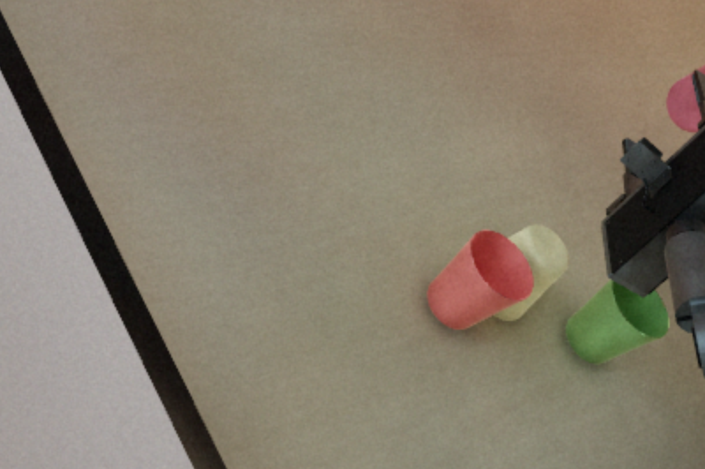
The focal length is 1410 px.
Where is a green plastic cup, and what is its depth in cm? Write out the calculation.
Position in the image: (635, 321)
Edges: (567, 337), (660, 298)
Size in the image = sqrt((660 - 567)**2 + (337 - 298)**2) = 101 px
Real size ~ 10.2 cm
Distance from the camera = focal length * real size / size in the image = 1410 * 10.2 / 101 = 142.4 cm
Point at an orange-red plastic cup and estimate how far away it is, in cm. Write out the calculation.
Position in the image: (476, 297)
Edges: (443, 324), (518, 248)
Size in the image = sqrt((518 - 443)**2 + (324 - 248)**2) = 107 px
Real size ~ 10.3 cm
Distance from the camera = focal length * real size / size in the image = 1410 * 10.3 / 107 = 135.7 cm
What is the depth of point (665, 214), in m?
1.230
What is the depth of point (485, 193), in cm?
152.2
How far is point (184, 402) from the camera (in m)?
1.055
